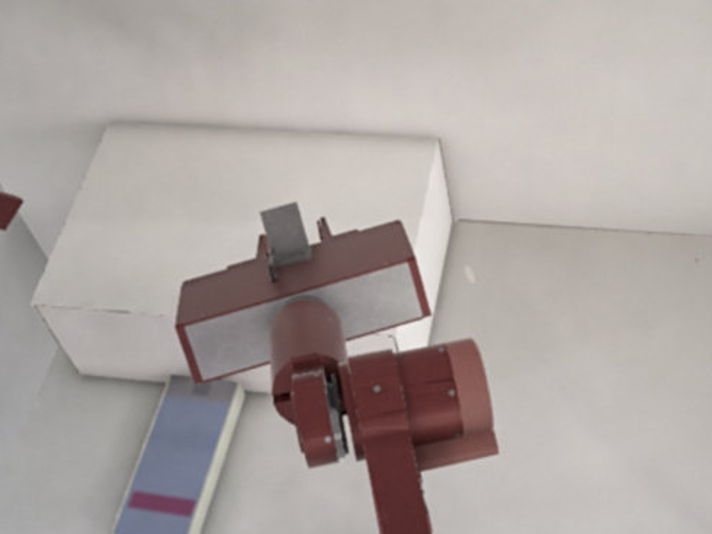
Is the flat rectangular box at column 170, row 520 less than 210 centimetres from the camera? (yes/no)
yes
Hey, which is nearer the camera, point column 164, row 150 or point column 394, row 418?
Point column 394, row 418, I think.
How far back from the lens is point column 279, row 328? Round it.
Roughly 73 centimetres from the viewpoint.
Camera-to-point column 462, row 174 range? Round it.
Point column 462, row 174 sits about 113 centimetres away.
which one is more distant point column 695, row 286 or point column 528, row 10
The farther one is point column 695, row 286.
